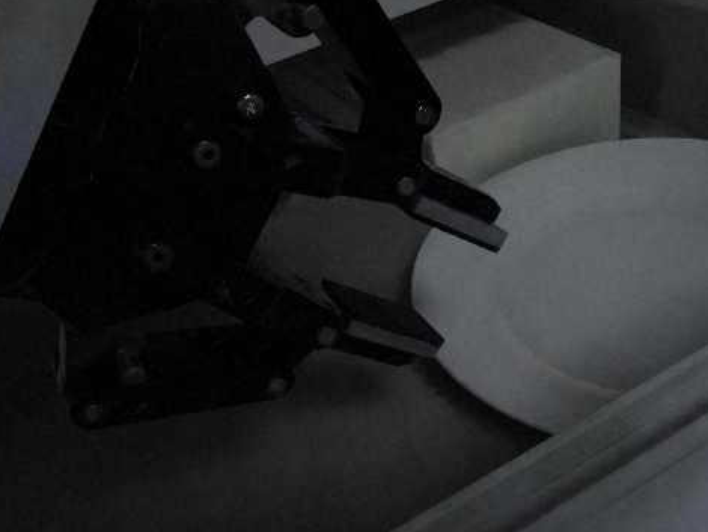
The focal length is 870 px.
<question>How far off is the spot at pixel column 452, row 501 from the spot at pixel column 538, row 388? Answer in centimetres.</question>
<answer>18 cm</answer>
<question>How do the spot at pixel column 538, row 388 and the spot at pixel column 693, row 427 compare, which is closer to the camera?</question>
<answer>the spot at pixel column 693, row 427</answer>
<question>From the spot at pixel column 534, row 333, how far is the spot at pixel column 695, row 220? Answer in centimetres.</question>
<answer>10 cm</answer>
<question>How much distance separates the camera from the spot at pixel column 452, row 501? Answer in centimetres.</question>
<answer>12 cm</answer>
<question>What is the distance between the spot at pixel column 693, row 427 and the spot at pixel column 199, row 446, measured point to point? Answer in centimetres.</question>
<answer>24 cm</answer>
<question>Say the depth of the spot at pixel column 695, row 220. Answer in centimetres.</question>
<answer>37 cm</answer>
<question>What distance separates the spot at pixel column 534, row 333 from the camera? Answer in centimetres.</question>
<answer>33 cm</answer>
